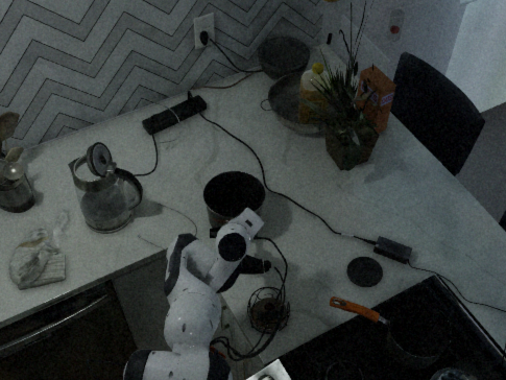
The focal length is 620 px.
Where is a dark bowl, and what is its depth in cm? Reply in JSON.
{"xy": [275, 51], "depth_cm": 242.9}
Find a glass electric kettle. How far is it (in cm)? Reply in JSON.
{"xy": [98, 208], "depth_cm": 191.3}
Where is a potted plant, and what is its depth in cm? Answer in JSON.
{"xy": [344, 149], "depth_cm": 207.6}
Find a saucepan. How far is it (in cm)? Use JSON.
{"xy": [409, 323], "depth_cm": 180.9}
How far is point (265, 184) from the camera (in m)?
2.14
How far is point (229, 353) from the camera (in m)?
1.45
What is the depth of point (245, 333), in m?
1.82
